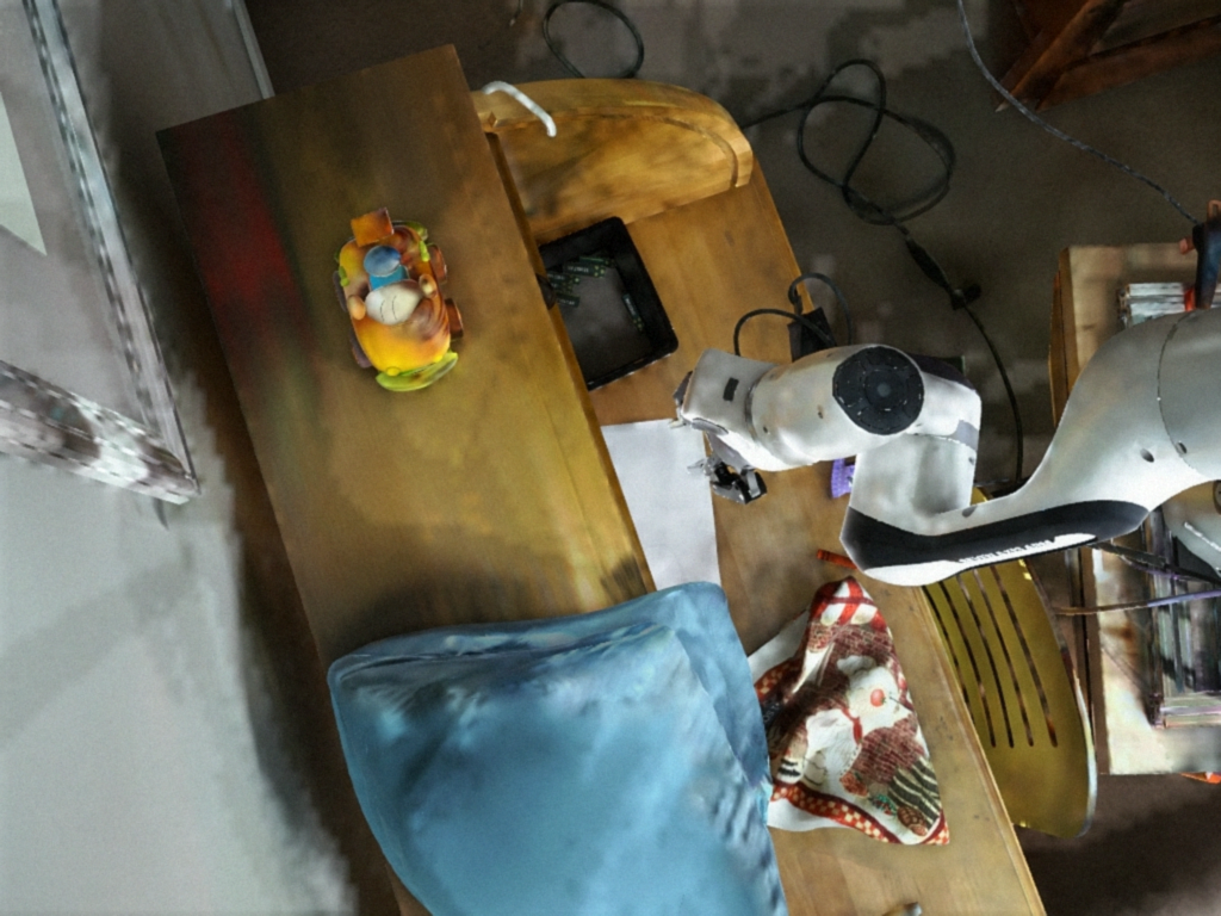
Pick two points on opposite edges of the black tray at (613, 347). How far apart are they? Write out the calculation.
Real size: about 17.0 cm
Edge pixels: (578, 230), (635, 371)
Size in pixels = sqrt((635 - 578)^2 + (371 - 230)^2) = 152 px
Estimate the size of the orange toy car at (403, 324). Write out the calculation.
Real size: about 13.3 cm
Edge pixels: (371, 212), (421, 387)
Size in pixels = sqrt((421 - 371)^2 + (387 - 212)^2) = 182 px
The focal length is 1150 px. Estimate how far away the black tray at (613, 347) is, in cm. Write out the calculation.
Distance from the camera = focal length * real size / size in pixels = 1150 * 17.0 / 152 = 128.6 cm
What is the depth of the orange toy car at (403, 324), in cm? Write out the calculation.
Distance from the camera = focal length * real size / size in pixels = 1150 * 13.3 / 182 = 84.0 cm
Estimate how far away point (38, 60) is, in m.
0.753
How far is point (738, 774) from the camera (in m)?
0.795
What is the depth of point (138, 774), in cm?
57.7
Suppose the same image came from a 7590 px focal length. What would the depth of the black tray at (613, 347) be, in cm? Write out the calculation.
Distance from the camera = focal length * real size / size in pixels = 7590 * 17.0 / 152 = 848.9 cm
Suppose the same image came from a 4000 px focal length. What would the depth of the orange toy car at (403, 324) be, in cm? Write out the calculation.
Distance from the camera = focal length * real size / size in pixels = 4000 * 13.3 / 182 = 292.3 cm
